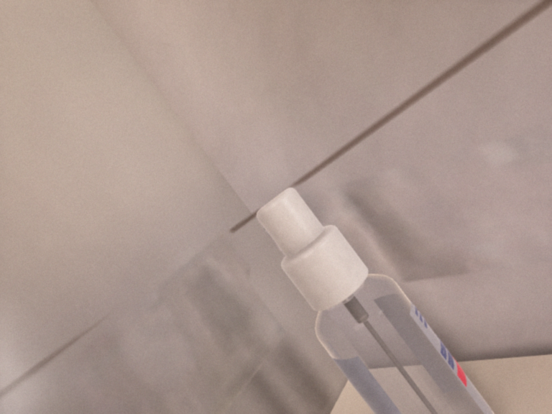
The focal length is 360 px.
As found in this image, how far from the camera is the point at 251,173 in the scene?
20.1 centimetres

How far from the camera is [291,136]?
0.567ft

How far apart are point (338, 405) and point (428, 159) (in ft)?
0.450

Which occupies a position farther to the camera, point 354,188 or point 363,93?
point 354,188

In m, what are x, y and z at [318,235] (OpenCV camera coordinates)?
(0.014, 0.009, 0.116)

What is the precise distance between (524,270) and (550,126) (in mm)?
56

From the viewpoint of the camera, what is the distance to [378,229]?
0.554 feet

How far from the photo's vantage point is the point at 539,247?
131 mm

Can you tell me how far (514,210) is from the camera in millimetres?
130

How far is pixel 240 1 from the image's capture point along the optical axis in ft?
0.508

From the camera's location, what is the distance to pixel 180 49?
0.616 ft

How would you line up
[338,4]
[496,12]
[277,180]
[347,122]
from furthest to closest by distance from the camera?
[277,180] → [347,122] → [338,4] → [496,12]

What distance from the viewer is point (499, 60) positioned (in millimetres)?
112

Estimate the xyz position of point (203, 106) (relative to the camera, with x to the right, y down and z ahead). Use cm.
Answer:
(-4.0, -5.5, 19.8)

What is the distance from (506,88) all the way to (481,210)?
0.148 feet

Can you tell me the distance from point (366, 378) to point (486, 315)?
7.9 centimetres

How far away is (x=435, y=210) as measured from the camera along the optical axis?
5.83 inches

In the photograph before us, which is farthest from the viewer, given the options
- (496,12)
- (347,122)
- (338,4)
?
(347,122)

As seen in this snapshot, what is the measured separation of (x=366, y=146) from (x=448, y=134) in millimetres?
32

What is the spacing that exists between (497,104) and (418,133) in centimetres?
2.7

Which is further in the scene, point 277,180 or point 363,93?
point 277,180

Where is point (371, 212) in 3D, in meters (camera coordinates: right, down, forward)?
(0.044, 0.002, 0.166)
